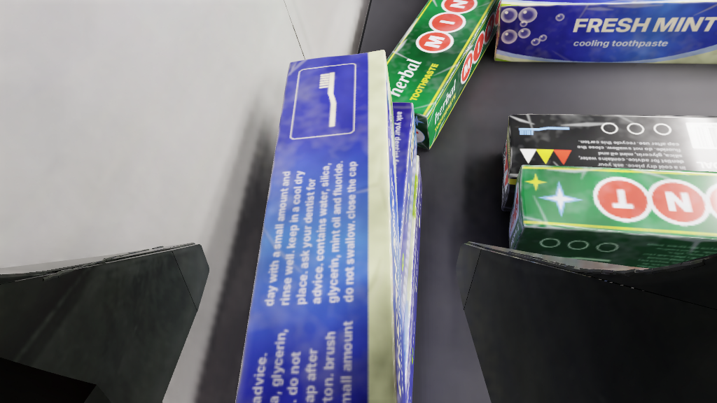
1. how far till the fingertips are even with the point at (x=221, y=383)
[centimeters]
The point at (x=221, y=383) is 1.3 cm ahead.
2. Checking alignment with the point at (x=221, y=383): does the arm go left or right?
left
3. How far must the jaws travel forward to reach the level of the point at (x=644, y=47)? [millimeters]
Looks like 213 mm.
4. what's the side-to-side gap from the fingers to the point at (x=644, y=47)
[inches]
It comes to 8.2 in to the right.
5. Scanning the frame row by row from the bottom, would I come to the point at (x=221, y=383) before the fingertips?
Yes.
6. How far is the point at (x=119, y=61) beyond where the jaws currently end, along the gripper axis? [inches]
Close to 2.0 in.
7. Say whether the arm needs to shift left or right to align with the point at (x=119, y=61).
It's left for the point at (x=119, y=61).
